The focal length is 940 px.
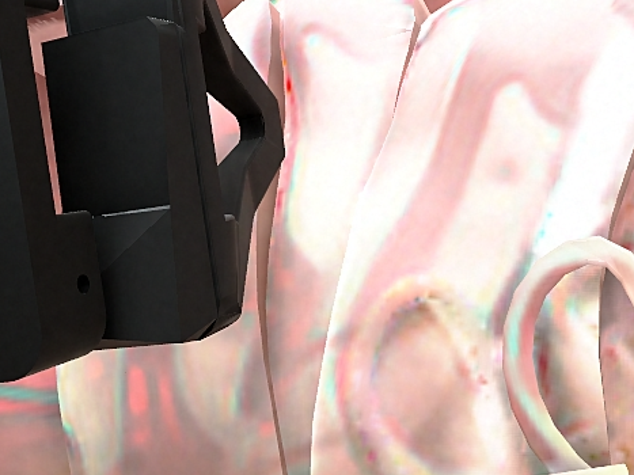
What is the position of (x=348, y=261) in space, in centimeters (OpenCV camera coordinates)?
(0.8, 0.6, 22.4)

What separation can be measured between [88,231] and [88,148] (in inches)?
0.66

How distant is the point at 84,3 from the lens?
0.140 metres

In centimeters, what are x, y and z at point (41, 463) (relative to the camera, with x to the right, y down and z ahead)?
(-6.8, 5.6, 24.0)

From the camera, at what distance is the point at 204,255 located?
0.134 meters

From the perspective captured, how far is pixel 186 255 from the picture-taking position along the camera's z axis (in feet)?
0.425

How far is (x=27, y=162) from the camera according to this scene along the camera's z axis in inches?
4.50

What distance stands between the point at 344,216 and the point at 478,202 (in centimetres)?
3.5

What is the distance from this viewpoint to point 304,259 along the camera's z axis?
22.9cm

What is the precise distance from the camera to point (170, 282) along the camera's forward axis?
12.7 cm

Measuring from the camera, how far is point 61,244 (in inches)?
4.66

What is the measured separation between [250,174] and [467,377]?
7.0 centimetres

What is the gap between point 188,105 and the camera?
0.439ft

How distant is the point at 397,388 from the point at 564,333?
0.128 ft

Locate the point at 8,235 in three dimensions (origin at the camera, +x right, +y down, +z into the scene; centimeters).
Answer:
(-3.7, 0.0, 11.4)

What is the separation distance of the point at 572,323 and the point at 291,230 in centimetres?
7.1

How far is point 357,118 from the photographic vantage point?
24.0 cm

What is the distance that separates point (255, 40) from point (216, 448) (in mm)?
105

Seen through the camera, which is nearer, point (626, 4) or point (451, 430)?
point (451, 430)

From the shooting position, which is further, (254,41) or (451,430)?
(254,41)
